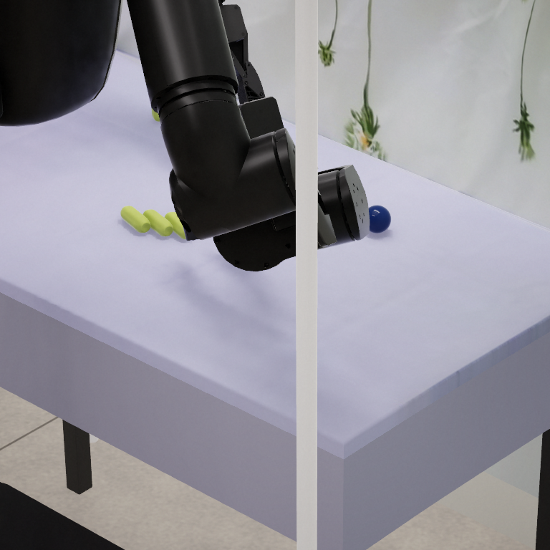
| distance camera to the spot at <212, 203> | 6.8 feet |
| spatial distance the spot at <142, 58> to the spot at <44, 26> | 0.7 feet |
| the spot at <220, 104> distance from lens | 6.7 feet |
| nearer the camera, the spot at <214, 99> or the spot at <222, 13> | the spot at <214, 99> |
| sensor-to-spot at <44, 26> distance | 7.4 feet |
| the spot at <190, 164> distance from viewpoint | 6.7 feet |
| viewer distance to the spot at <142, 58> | 6.9 feet |
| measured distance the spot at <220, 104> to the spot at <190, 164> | 0.2 feet |
